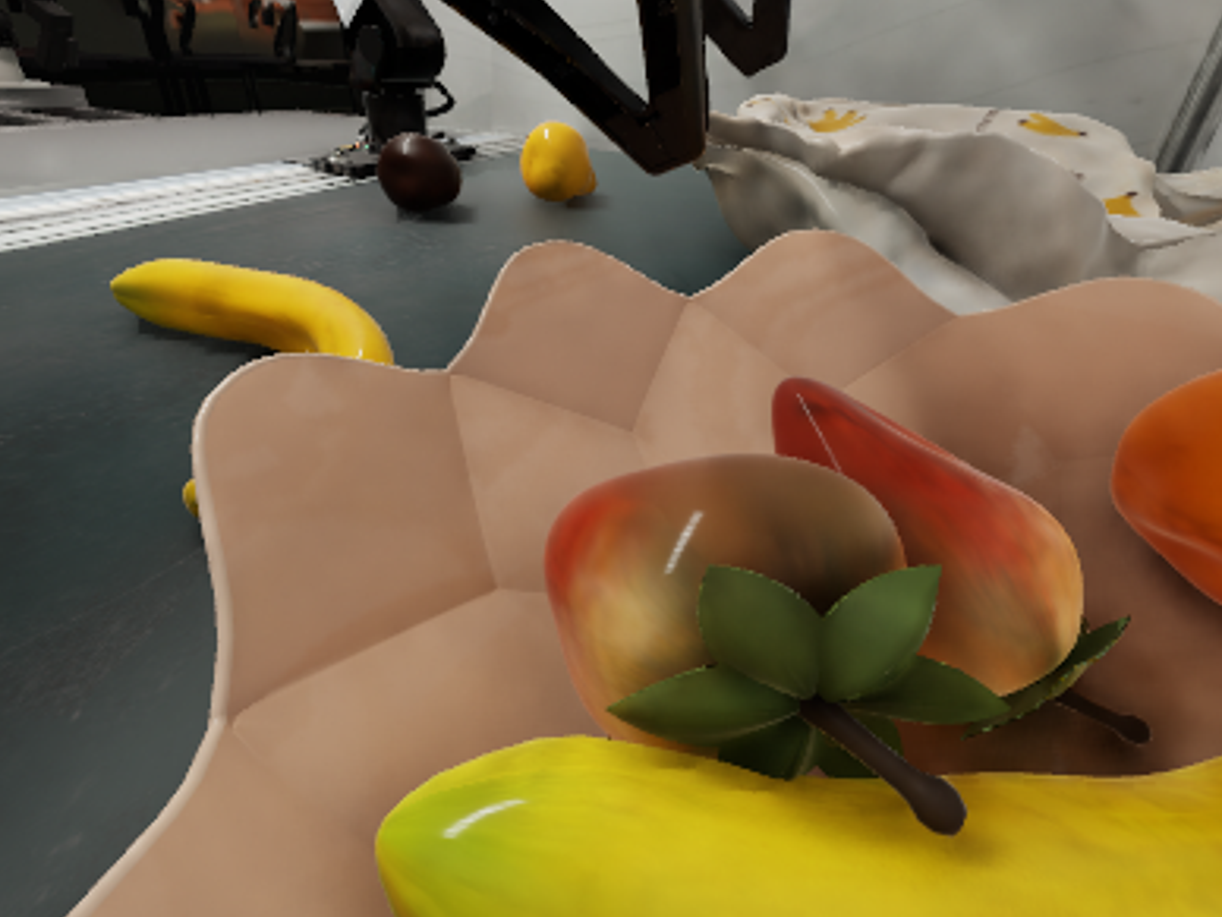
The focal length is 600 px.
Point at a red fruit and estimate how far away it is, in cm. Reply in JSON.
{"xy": [826, 622], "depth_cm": 6.5}
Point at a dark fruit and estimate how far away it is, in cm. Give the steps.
Pixel: (429, 187)
Edge pixels: (384, 189), (453, 154)
Apparent span = sqrt((453 - 384)^2 + (189 - 154)^2) = 77 px
Actual span: about 6.0 cm
Distance = focal length * actual span / apparent span = 600 * 6.0 / 77 = 46.8 cm
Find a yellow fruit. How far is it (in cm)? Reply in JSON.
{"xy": [555, 174], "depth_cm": 52.1}
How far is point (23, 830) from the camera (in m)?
0.103
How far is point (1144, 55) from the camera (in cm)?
62.1
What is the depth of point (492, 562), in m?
0.121
